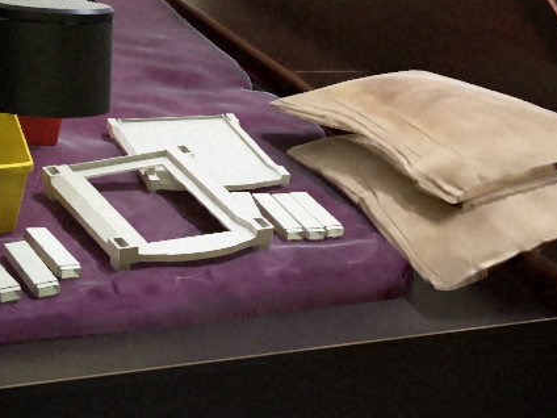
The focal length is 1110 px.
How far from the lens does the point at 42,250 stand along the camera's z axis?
5.821 feet

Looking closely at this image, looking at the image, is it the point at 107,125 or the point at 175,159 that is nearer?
the point at 175,159

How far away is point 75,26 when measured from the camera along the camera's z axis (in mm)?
1047

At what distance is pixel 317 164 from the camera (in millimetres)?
2262

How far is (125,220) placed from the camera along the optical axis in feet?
6.160

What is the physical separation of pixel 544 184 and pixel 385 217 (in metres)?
0.297

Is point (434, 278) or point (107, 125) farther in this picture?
point (107, 125)

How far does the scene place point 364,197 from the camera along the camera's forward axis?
83.17 inches

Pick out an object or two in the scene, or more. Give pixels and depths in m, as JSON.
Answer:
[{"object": "beige pillow", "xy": [476, 147], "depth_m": 1.992}]

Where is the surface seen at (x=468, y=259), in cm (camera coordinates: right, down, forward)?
(32.2, 8.6, 188.7)

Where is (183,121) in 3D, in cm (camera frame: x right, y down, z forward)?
(-20.7, -19.0, 240.8)

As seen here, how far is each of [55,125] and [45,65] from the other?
3.679 ft

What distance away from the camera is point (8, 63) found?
1.055 meters

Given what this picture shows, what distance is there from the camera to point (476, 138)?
6.589ft

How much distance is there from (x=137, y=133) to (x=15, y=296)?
73.2 centimetres

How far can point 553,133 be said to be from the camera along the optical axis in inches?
81.83

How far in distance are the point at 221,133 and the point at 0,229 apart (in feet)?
2.095

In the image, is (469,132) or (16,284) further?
(469,132)
